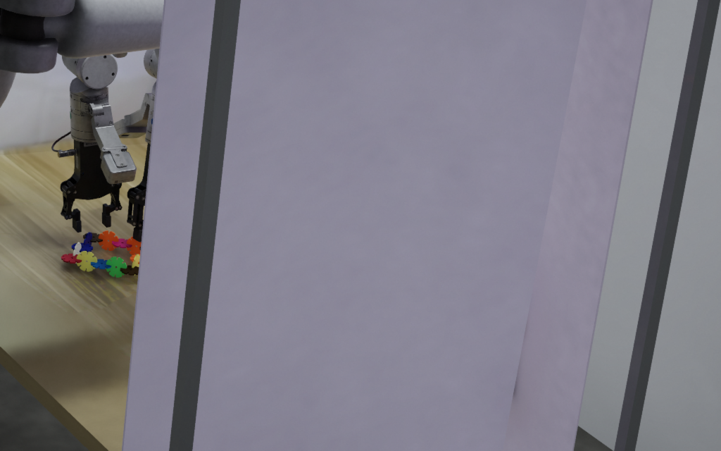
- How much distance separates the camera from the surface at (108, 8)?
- approximately 2.89 m
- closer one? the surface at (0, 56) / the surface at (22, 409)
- the surface at (0, 56)
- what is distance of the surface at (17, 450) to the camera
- approximately 4.38 m
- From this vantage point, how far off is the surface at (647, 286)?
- approximately 3.04 m
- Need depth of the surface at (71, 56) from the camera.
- approximately 2.90 m
